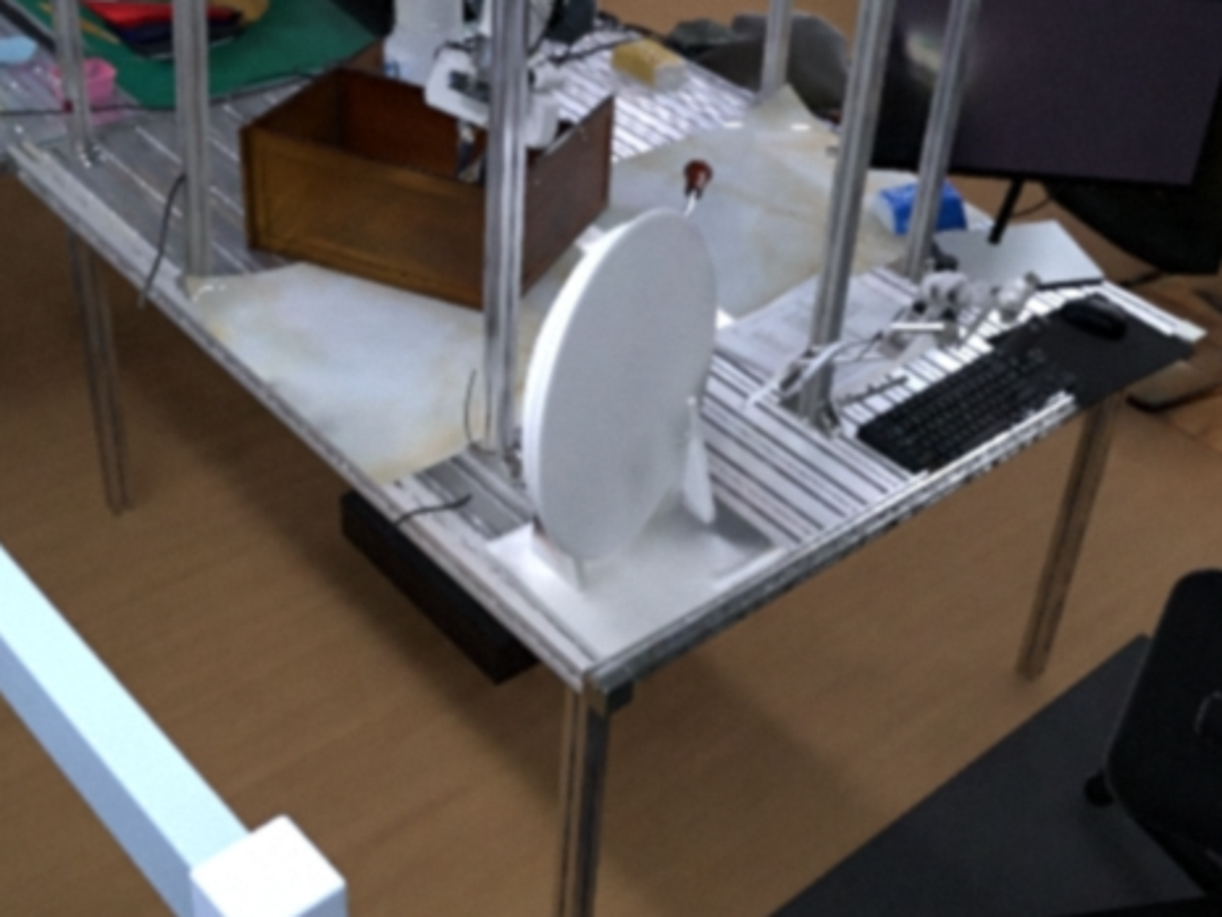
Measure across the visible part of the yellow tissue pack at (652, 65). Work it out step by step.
Real span ≈ 14.7 cm
Opposite edges: (615, 47), (685, 82)
Span in the image = √((685 - 615)² + (82 - 47)²) = 78 px
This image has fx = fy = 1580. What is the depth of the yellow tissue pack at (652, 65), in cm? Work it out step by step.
Depth = focal length × real span / span in the image = 1580 × 14.7 / 78 = 297.8 cm
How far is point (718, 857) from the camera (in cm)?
240.8
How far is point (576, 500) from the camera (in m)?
1.647
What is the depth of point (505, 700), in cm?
263.2
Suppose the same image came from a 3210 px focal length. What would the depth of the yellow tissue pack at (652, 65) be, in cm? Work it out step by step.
Depth = focal length × real span / span in the image = 3210 × 14.7 / 78 = 605.0 cm
